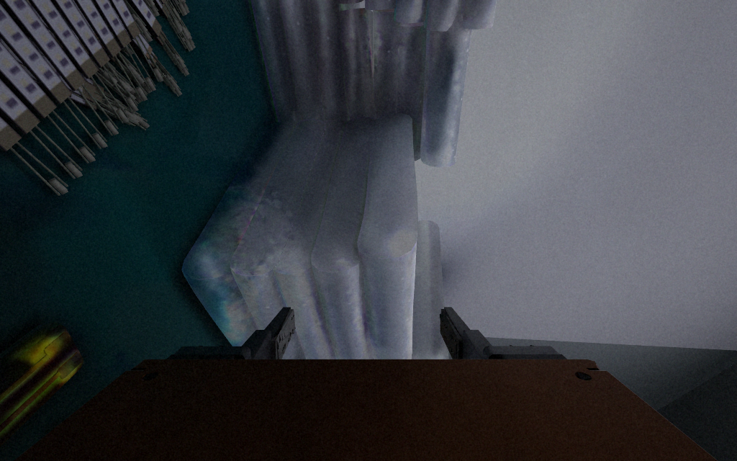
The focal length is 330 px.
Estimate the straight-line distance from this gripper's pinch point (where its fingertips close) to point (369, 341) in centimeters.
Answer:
20.5

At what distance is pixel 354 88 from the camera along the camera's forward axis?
48.9 centimetres

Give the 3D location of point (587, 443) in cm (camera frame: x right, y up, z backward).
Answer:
(5.1, -5.0, -7.8)

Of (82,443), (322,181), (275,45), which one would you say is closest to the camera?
(82,443)

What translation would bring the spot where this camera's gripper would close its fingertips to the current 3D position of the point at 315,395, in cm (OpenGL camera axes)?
(-1.4, 0.6, 10.1)

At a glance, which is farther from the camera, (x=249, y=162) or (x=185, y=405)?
(x=249, y=162)

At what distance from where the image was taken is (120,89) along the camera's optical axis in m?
0.23

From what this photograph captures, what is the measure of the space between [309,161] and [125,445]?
1.142 ft

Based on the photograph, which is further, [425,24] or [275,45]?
[275,45]

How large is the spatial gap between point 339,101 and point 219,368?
0.46 meters

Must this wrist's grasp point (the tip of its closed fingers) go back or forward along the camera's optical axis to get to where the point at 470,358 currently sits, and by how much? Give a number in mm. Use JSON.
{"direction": "back", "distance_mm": 51}

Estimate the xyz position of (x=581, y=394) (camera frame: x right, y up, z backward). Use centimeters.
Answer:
(6.1, -4.7, -9.6)

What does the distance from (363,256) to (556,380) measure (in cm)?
18.9

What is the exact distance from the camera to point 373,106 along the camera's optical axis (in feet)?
1.66

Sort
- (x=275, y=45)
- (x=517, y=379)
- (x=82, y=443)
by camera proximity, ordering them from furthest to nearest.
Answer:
(x=275, y=45) > (x=517, y=379) > (x=82, y=443)

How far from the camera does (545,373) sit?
0.11 metres

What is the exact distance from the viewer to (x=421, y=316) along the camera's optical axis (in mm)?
446

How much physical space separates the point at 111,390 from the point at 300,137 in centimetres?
38.3

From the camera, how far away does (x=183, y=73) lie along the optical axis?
11.58 inches

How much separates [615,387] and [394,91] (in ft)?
1.54

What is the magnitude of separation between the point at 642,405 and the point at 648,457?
0.02 meters

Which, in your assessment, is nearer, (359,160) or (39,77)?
(39,77)

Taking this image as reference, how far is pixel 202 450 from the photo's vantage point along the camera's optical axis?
7.6cm

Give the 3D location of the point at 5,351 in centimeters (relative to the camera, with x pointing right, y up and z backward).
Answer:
(-17.7, -5.9, -16.3)

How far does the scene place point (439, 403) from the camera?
92 mm

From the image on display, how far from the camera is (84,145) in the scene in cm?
20.0

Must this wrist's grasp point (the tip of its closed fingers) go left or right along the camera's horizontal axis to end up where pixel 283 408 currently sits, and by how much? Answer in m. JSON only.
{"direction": "left", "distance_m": 0.022}
